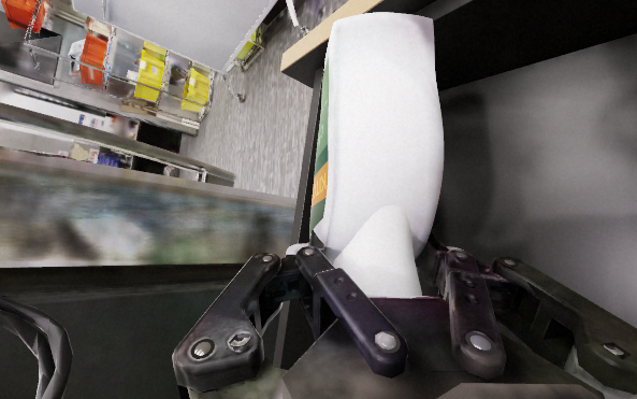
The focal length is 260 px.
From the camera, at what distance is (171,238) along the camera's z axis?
21.6cm

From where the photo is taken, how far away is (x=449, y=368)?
67 millimetres

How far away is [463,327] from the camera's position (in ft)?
0.237

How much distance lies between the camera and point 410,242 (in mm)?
123

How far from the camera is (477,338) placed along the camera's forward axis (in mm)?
68

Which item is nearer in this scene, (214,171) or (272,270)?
(272,270)

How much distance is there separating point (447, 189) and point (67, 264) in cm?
28.9

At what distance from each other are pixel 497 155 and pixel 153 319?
0.299 meters

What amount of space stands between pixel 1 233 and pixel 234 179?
17.41 inches

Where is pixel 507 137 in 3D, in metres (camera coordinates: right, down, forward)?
(0.136, -0.045, 0.185)

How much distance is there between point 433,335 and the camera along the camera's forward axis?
0.077m

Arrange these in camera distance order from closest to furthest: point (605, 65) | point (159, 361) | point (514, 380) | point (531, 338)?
point (514, 380) → point (531, 338) → point (605, 65) → point (159, 361)

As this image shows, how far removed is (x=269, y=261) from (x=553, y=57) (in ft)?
0.731

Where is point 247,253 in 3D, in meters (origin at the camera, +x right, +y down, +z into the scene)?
(-0.073, 0.055, 0.261)

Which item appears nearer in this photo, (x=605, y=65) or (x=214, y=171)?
(x=605, y=65)

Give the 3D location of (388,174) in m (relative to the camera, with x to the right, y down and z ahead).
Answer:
(0.030, -0.011, 0.112)

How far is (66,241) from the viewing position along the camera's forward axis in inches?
6.93

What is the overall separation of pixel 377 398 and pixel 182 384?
0.050 metres

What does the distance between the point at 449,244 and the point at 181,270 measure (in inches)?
9.14

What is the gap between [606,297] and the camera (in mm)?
138

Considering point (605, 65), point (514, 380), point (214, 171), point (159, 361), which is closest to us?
point (514, 380)

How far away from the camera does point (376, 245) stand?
117 millimetres

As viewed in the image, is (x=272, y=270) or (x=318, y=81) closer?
(x=272, y=270)
